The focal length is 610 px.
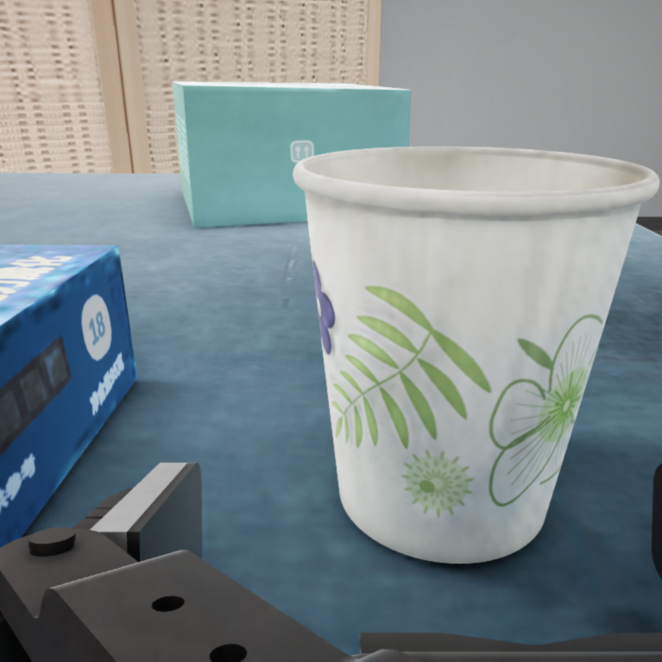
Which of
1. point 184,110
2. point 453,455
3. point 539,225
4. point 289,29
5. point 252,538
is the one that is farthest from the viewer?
point 289,29

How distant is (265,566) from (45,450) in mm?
63

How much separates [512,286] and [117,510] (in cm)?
7.1

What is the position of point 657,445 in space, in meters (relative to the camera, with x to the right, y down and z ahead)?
(0.095, 0.033, 0.179)

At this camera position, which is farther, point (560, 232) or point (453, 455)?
point (453, 455)

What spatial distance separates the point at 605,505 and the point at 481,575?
43mm

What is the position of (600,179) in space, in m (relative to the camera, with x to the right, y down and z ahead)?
(0.060, -0.034, 0.138)

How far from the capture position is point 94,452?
17.5 cm

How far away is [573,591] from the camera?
12.8 cm

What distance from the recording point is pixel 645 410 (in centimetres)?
19.8

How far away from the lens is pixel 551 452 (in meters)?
0.127

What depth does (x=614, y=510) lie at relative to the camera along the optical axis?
0.152 m

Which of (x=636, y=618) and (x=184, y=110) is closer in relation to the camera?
(x=636, y=618)

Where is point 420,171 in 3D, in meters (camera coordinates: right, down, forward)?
(0.024, -0.042, 0.161)

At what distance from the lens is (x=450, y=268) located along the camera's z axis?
10.3 centimetres

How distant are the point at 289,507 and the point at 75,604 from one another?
0.355ft

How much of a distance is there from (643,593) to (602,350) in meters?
0.131

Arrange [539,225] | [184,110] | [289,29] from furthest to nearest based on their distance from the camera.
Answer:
[289,29]
[184,110]
[539,225]

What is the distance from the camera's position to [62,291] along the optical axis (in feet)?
0.532

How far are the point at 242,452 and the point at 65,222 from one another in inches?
13.84

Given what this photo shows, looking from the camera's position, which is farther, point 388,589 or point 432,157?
point 432,157

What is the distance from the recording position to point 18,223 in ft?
1.486

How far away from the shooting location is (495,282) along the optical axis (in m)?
0.103
